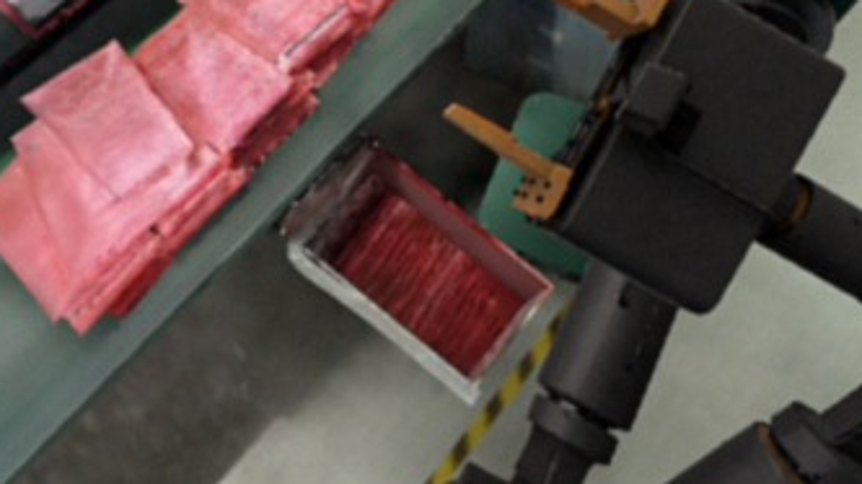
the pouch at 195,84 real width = 176 mm
